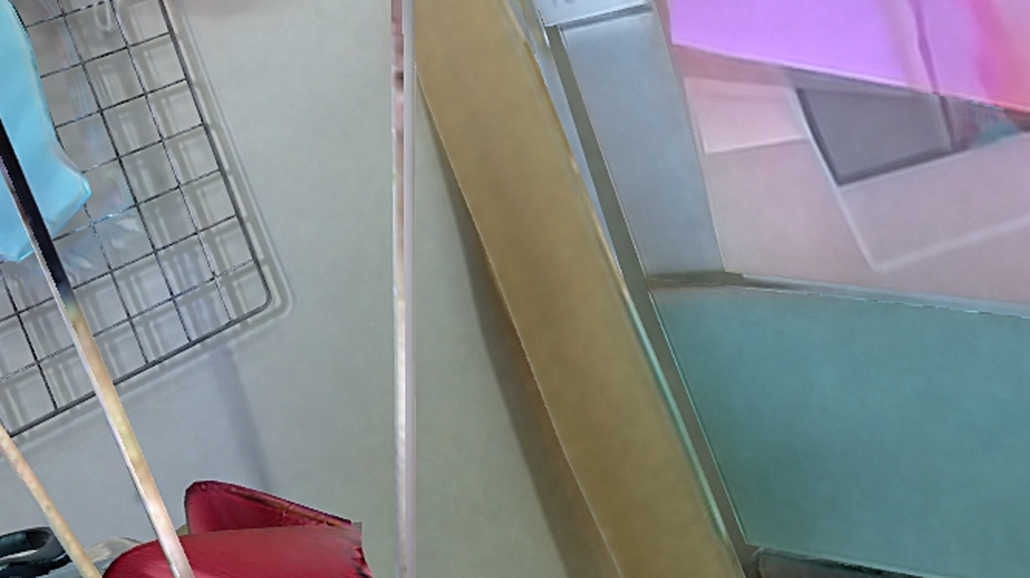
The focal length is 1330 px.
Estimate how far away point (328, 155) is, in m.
1.26
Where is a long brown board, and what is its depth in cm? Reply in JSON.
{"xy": [470, 71], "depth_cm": 124.4}
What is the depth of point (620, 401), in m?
1.28
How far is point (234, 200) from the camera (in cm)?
117.0
